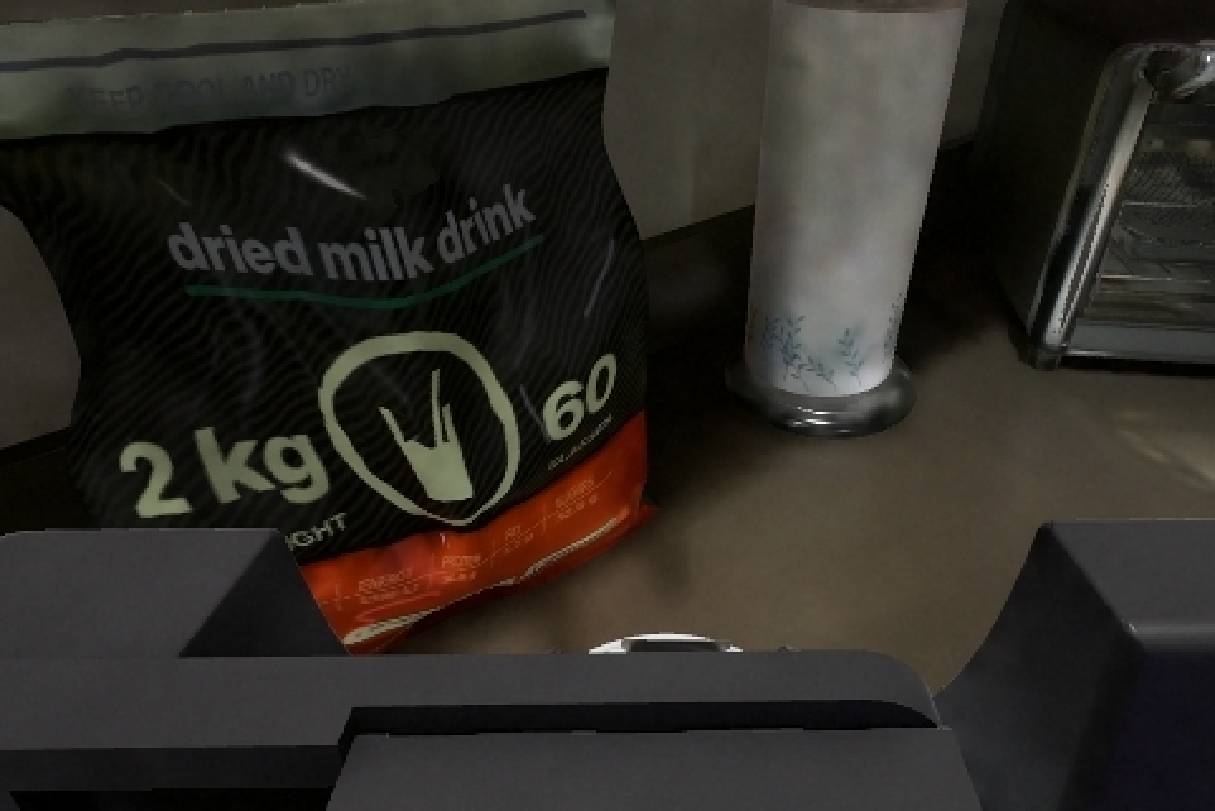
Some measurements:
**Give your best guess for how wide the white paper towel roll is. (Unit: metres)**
roughly 0.117m

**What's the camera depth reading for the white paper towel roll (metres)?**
roughly 0.518m

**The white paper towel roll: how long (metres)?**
roughly 0.280m

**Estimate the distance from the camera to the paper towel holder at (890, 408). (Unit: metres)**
roughly 0.607m

